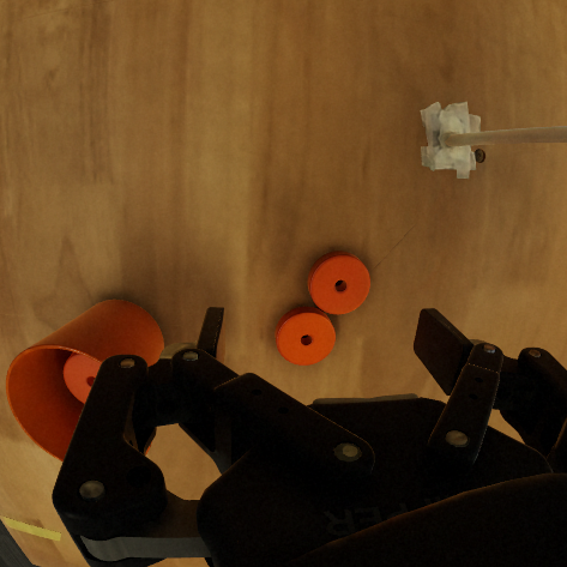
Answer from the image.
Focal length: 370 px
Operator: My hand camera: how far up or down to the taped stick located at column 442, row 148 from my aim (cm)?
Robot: up: 8.0
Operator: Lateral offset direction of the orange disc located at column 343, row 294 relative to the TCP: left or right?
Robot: right
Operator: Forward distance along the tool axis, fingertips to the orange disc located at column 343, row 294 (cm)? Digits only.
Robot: 4.6
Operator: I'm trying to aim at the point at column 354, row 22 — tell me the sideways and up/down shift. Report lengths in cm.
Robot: right: 2.7 / up: 15.1
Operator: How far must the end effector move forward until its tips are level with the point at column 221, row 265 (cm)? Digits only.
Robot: 5.6
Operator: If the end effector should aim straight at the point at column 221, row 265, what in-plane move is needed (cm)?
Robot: left: 4.9 / up: 0.6
